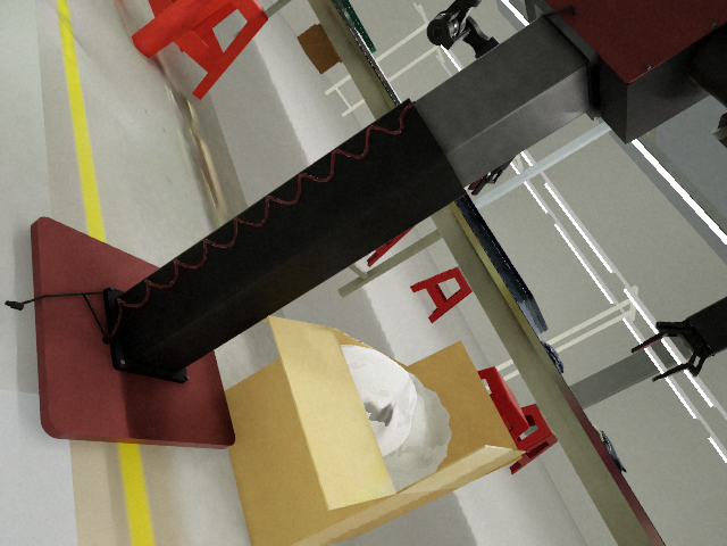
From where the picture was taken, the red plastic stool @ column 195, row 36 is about 85.1 in away.
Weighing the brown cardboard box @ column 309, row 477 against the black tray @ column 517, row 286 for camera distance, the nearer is the brown cardboard box.
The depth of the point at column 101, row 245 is 45.5 in.
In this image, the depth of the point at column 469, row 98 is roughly 34.5 in.
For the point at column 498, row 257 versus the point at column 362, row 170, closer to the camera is the point at column 362, row 170.
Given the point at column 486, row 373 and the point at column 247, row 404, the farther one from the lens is the point at column 486, row 373.
